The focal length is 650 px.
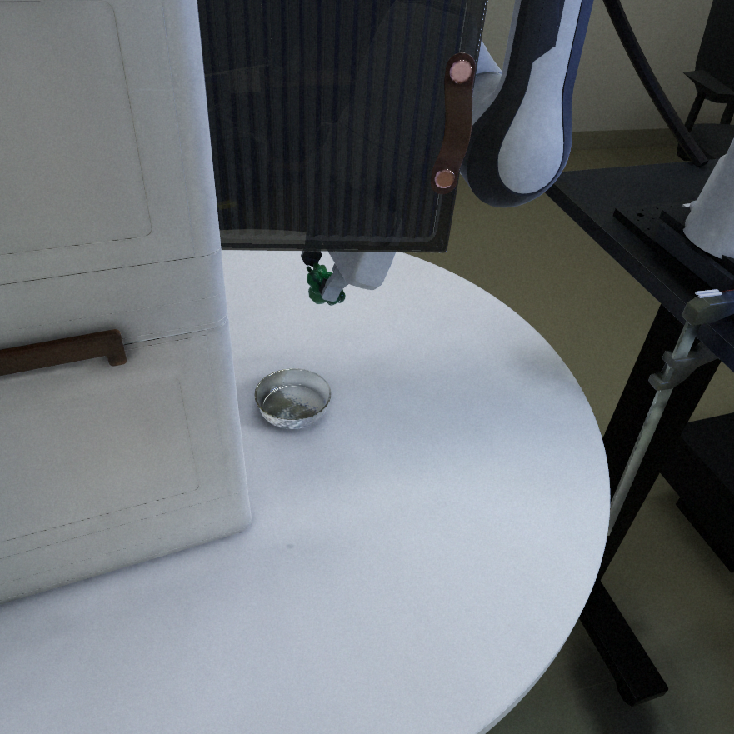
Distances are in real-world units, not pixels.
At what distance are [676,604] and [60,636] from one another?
4.359 feet

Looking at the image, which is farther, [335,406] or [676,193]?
[676,193]

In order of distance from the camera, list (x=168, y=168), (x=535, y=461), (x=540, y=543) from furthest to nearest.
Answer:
(x=535, y=461)
(x=540, y=543)
(x=168, y=168)

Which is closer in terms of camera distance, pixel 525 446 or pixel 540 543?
pixel 540 543

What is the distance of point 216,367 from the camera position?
535 mm

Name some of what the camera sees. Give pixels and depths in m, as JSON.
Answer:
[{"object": "round metal container", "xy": [284, 397], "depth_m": 0.839}]

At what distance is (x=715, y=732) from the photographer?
1.23m

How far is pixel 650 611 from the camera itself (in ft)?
4.68

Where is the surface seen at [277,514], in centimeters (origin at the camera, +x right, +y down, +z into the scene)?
(-9.7, 16.0, 70.4)

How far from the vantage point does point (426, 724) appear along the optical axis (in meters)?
0.55

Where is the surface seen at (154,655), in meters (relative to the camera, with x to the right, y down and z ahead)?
(-0.190, 0.258, 0.581)

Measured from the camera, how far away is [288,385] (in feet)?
2.81

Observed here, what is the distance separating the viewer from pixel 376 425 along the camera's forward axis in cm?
81.4

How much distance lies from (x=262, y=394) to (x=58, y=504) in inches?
12.31

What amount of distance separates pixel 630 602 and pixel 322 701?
1111mm

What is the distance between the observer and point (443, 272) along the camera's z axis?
43.17 inches

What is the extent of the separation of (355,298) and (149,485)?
51.6 centimetres

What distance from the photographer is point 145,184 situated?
41.9 cm
